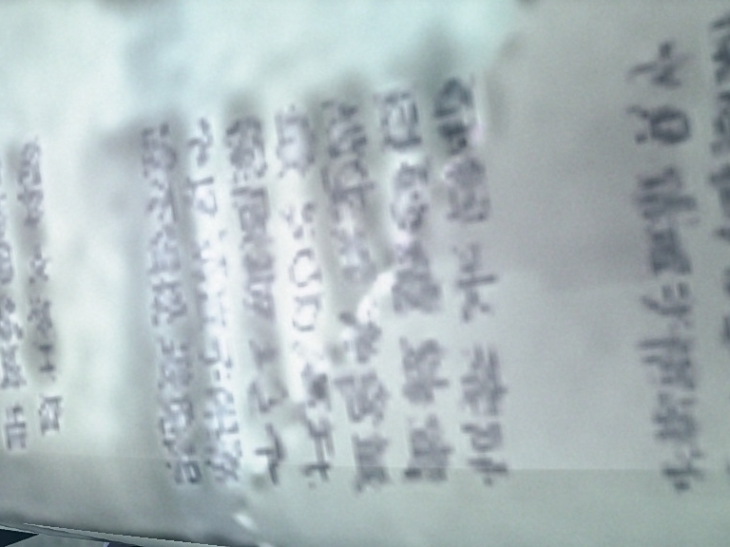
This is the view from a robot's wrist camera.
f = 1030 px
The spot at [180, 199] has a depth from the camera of 8.8 centimetres.
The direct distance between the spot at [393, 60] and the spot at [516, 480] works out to 3.2 centimetres.
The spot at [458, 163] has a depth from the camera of 7.5 centimetres.
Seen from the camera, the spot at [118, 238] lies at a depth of 9.2 centimetres.
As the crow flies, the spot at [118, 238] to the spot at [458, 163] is 3.4 centimetres.
